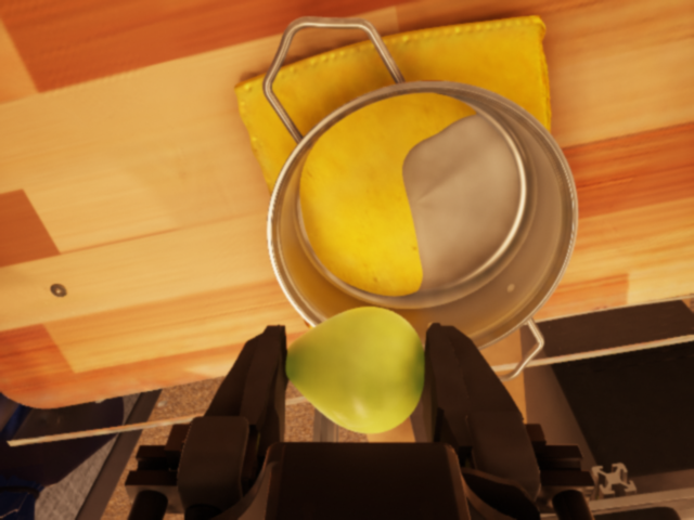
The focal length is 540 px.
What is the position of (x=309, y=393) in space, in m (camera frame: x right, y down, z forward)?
(-0.010, 0.036, 0.146)

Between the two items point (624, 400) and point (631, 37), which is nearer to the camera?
point (631, 37)

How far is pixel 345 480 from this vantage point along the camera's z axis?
78mm

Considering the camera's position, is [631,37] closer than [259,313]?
Yes

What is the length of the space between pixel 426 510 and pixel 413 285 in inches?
5.73

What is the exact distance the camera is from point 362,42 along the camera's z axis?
6.85 inches

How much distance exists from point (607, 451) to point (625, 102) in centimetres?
35.8

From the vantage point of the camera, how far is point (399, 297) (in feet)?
0.719

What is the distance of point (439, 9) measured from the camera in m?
0.171

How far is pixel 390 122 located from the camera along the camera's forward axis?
18.2 centimetres

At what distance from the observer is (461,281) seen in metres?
0.216

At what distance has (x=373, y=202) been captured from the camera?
0.197 metres

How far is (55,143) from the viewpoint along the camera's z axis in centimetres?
19.3

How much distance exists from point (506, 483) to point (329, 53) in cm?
13.4

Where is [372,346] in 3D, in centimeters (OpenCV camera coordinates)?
(0.6, 2.2, 13.7)

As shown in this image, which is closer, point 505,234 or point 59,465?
point 505,234

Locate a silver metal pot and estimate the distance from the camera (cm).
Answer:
(486, 259), 21.1 cm

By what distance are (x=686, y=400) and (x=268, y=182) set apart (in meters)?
0.453

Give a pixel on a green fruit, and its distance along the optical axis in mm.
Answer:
(349,387), 135 mm
